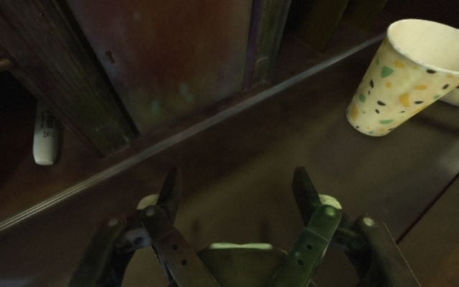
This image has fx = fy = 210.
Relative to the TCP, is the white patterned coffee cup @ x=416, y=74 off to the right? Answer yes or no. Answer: yes
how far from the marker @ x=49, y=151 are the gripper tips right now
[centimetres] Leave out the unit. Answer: 20.7
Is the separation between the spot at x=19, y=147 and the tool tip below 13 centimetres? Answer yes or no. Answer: no
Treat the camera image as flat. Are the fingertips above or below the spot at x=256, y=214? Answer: above
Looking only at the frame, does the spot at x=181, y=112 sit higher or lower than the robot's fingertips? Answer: higher
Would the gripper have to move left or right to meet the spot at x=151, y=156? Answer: left
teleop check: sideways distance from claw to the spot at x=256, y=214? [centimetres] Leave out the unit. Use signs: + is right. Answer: 2.1
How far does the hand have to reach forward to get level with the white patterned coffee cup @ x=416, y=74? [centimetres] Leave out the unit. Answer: 5.9
